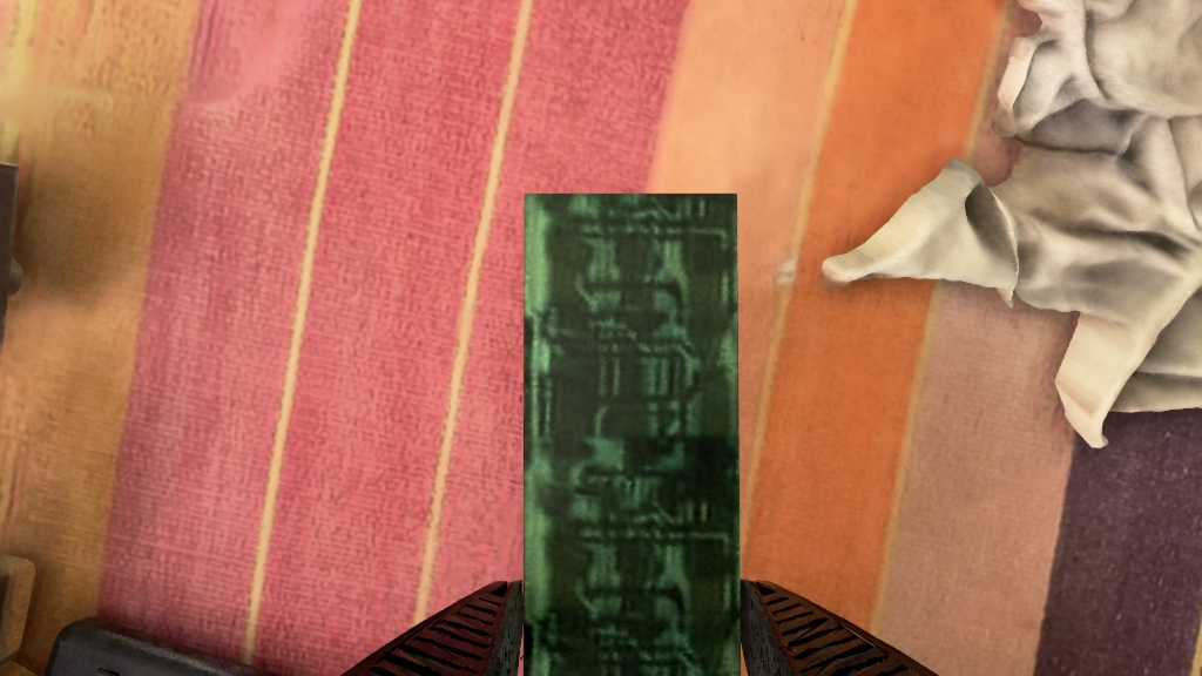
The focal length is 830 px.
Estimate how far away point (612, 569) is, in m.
0.155
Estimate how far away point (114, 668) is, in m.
0.209
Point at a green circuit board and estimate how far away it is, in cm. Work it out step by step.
Pixel: (615, 306)
Endpoints: (523, 434), (739, 434)
Apparent span = 739 - 523 = 216 px
True span ~ 4.0 cm
Distance from the camera = focal length * true span / apparent span = 830 * 4.0 / 216 = 15.4 cm
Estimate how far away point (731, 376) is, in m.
0.156
